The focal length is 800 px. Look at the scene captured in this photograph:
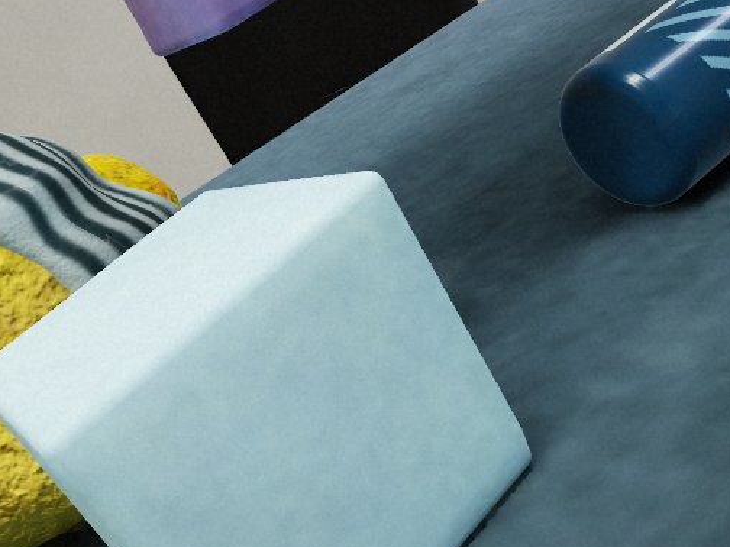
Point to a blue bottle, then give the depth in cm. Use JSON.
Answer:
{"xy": [652, 91], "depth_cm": 20.3}

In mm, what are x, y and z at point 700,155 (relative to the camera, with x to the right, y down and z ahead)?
(85, -30, 208)

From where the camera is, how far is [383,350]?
138 millimetres

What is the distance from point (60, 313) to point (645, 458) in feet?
0.392

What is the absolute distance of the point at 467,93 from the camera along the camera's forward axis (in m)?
0.430

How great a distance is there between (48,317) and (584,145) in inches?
5.97

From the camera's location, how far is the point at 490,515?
0.157m

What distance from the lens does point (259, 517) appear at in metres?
0.125

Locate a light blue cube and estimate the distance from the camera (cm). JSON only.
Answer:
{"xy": [232, 339], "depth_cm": 12.1}

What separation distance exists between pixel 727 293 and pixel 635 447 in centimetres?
4.9

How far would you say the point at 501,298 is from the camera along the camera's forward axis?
22.7 centimetres

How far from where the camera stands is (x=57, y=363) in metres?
0.135

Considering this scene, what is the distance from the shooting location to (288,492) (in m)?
0.128

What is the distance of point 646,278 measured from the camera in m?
0.200

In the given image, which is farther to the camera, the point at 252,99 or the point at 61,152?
the point at 252,99

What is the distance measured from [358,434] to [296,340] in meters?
0.021

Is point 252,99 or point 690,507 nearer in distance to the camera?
point 690,507

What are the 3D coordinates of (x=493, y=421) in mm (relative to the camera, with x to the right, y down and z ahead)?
(25, 29, 154)

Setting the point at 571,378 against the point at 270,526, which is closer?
the point at 270,526
